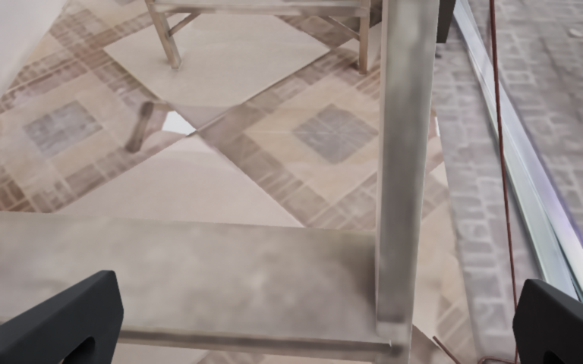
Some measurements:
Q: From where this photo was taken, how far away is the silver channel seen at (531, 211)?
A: 88.3 centimetres
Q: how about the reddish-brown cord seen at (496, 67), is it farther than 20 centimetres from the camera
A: Yes
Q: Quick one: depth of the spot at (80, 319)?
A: 9.6 centimetres
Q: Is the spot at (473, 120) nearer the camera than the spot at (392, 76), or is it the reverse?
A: The spot at (392, 76)
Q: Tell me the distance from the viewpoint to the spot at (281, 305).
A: 31.3 centimetres
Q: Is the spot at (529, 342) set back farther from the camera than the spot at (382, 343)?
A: No
